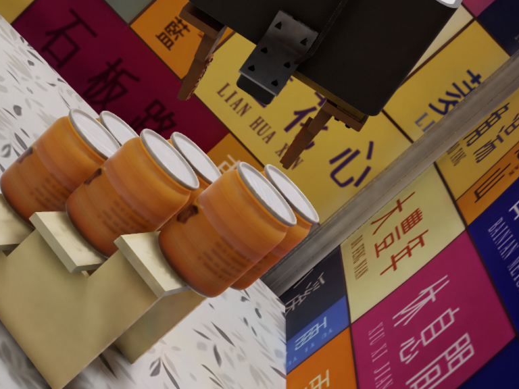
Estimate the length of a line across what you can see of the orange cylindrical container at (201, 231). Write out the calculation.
Real span ≈ 6.5 cm
Edge pixels: (196, 197), (254, 264)
Span in pixels = √((254 − 196)² + (264 − 197)²) = 89 px
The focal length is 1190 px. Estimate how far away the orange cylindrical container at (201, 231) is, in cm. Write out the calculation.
Distance from the camera = focal length × real span ÷ span in pixels = 1190 × 6.5 ÷ 89 = 86.9 cm
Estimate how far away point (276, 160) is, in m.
1.613
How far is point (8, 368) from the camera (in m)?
0.855
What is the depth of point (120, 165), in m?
0.889
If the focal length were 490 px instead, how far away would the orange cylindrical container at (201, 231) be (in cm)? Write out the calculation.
Distance from the camera = focal length × real span ÷ span in pixels = 490 × 6.5 ÷ 89 = 35.8 cm
